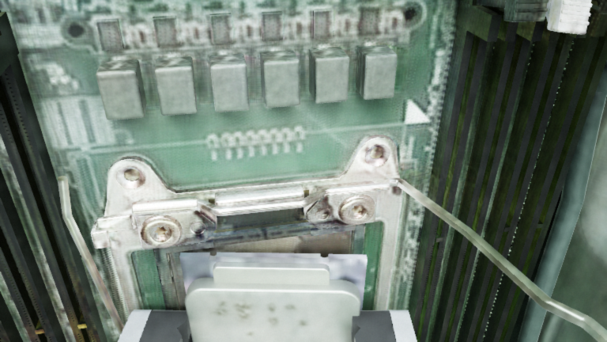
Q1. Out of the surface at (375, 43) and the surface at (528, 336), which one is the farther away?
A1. Of the surface at (375, 43) and the surface at (528, 336), the one sitting further away is the surface at (528, 336).

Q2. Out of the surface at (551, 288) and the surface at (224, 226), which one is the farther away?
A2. Of the surface at (551, 288) and the surface at (224, 226), the one sitting further away is the surface at (551, 288).

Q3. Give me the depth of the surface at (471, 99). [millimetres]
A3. The depth of the surface at (471, 99) is 112 mm.

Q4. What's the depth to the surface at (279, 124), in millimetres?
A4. The z-distance from the camera to the surface at (279, 124) is 110 mm.

